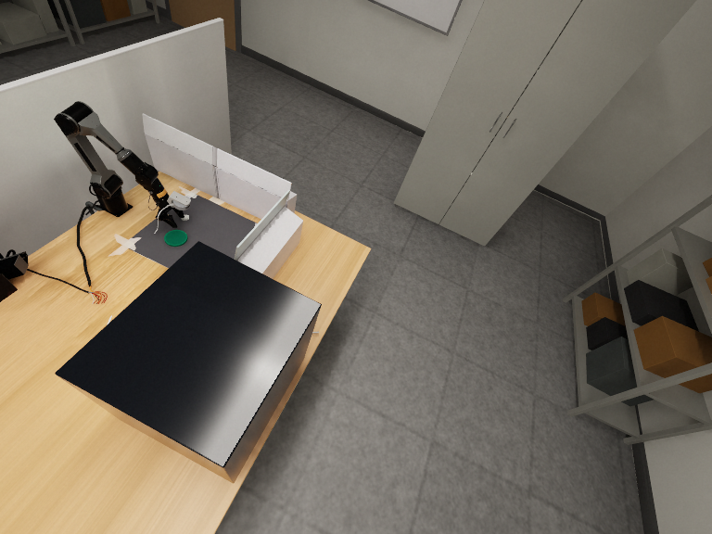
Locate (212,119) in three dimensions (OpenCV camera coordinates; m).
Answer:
(-1.032, -1.066, 2.368)

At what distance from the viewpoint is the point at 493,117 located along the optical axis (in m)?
2.17

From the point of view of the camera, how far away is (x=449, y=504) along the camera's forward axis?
1.70 metres

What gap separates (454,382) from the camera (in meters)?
2.11

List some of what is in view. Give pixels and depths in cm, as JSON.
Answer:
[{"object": "upright panel box", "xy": [262, 256], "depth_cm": 123.7}, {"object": "long white barrier", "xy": [162, 146], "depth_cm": 144.1}]

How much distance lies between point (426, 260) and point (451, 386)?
101.7cm

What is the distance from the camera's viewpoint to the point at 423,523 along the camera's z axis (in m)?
1.62

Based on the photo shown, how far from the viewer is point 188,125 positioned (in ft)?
7.15

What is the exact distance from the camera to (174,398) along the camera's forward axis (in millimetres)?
674

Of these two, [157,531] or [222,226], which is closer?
[157,531]

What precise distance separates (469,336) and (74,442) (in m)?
2.15

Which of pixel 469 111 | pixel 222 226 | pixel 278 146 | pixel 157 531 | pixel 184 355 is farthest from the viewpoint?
pixel 278 146

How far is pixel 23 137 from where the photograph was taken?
4.438 ft

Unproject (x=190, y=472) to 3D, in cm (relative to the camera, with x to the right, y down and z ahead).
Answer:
(-47.1, 58.5, 93.6)

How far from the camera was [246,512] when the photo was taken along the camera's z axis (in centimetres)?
148.5

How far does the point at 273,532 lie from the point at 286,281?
3.708ft

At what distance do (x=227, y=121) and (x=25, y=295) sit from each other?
6.185ft

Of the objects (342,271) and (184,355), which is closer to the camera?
(184,355)
